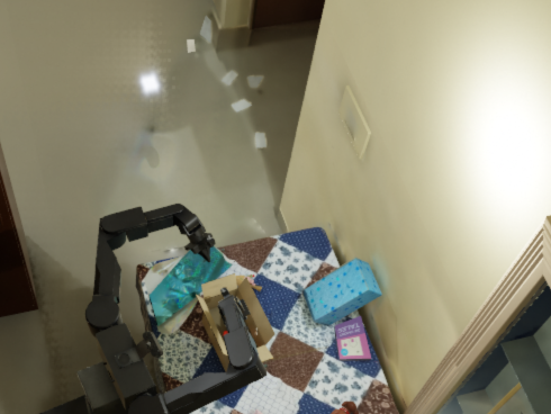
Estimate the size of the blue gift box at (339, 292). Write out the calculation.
Physical size: about 29.1 cm
Opposite edges: (309, 310), (372, 273)
Size in the image = sqrt((372 - 309)^2 + (310 - 273)^2) = 73 px
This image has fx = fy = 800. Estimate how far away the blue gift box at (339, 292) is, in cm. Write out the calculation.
Distance from the camera = focal length * physical size / size in the image = 800 * 29.1 / 73 = 318.9 cm
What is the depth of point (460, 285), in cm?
250.6
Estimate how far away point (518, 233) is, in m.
2.133
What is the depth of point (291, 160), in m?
3.911
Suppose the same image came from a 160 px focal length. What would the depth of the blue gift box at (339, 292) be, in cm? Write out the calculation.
Distance from the camera = focal length * physical size / size in the image = 160 * 29.1 / 73 = 63.8 cm
